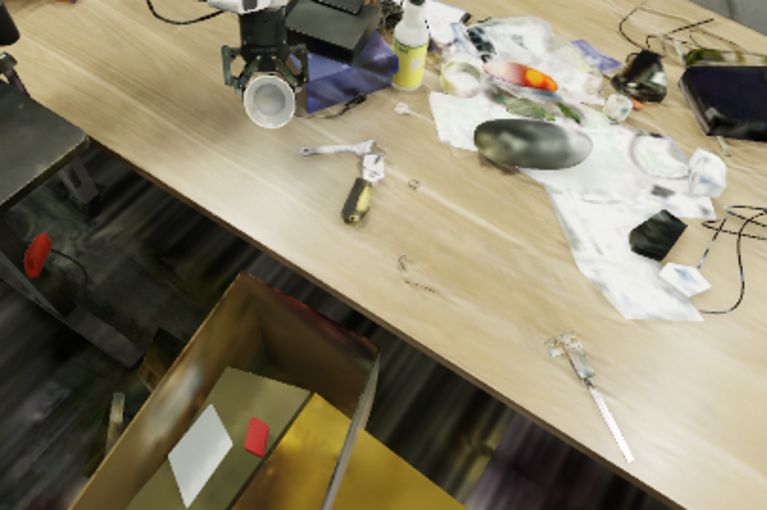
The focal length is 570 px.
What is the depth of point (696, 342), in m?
1.016
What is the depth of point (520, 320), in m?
1.001
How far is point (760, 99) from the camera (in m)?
1.253
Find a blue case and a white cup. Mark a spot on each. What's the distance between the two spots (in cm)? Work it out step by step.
Blue case: pixel (339, 84), depth ≈ 114.1 cm
White cup: pixel (271, 91), depth ≈ 108.1 cm
Offset across the image ≈ 12.8 cm
Depth offset = 114.1 - 108.1 = 6.0 cm
Distance = sqrt(offset across the image^2 + depth offset^2) = sqrt(12.8^2 + 6.0^2) = 14.1 cm
